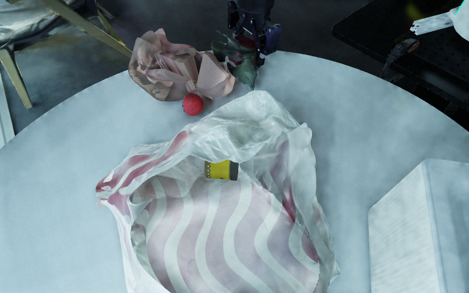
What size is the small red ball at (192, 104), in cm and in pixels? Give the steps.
True span ≈ 4.4 cm
Endpoints: (189, 115), (196, 94)
Span in the image = sqrt((196 - 189)^2 + (115 - 94)^2) = 22 px
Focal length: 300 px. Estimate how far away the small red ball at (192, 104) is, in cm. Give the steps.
Depth = focal length * true span / span in the image = 300 * 4.4 / 22 = 60.0 cm
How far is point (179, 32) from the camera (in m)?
2.044
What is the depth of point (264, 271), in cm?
43.7
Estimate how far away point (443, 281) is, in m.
0.273
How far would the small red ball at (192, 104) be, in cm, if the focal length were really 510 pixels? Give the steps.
Depth = focal length * true span / span in the image = 510 * 4.4 / 22 = 102.0 cm
